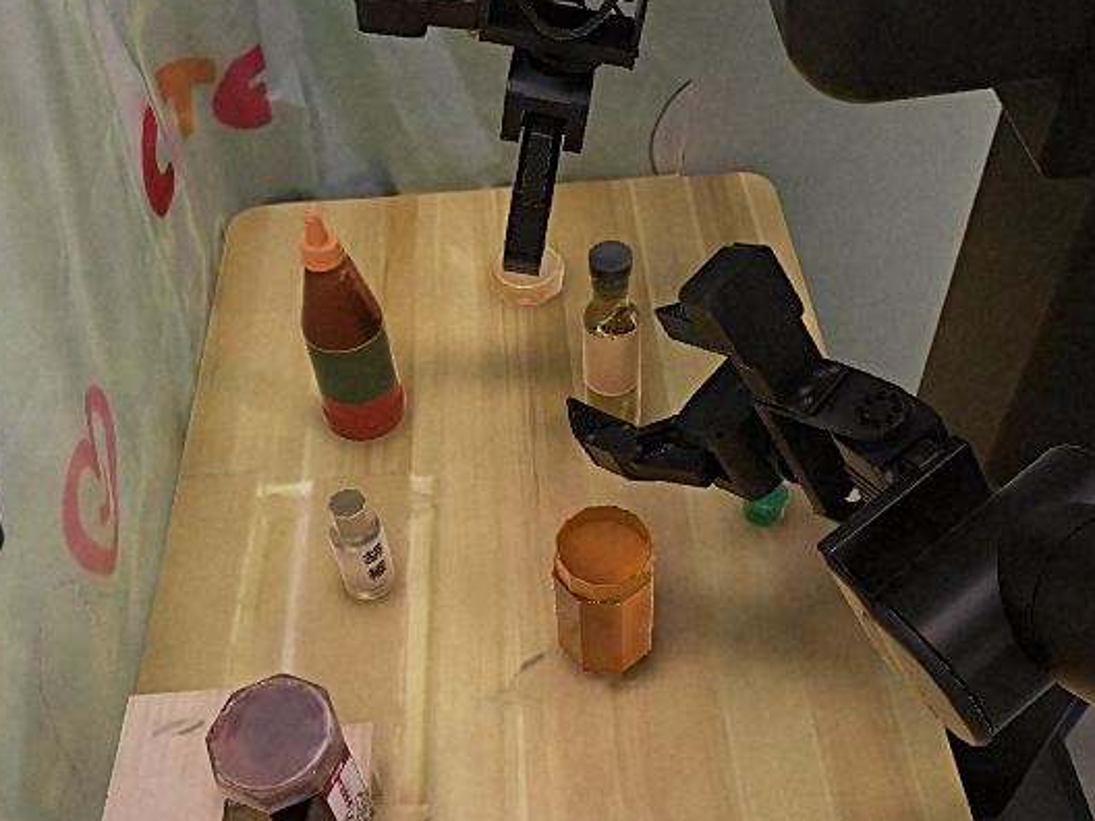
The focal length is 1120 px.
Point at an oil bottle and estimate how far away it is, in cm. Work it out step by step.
Pixel: (602, 341)
Opposite edges: (583, 358), (640, 358)
Size in pixels = 640 − 583 = 57 px
Real size ≈ 4.4 cm
Depth = focal length × real size ÷ size in pixels = 1120 × 4.4 ÷ 57 = 86.5 cm
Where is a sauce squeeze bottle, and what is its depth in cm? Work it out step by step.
Pixel: (349, 326)
Opposite edges: (311, 359), (389, 338)
Size in pixels = √((389 − 311)² + (359 − 338)²) = 81 px
Real size ≈ 6.2 cm
Depth = focal length × real size ÷ size in pixels = 1120 × 6.2 ÷ 81 = 85.7 cm
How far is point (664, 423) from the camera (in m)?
0.672
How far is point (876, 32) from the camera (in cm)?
47.6
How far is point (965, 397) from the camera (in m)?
0.790
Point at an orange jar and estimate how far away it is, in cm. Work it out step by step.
Pixel: (592, 550)
Opposite edges: (553, 589), (652, 589)
Size in pixels = 652 − 553 = 99 px
Real size ≈ 6.5 cm
Depth = focal length × real size ÷ size in pixels = 1120 × 6.5 ÷ 99 = 73.5 cm
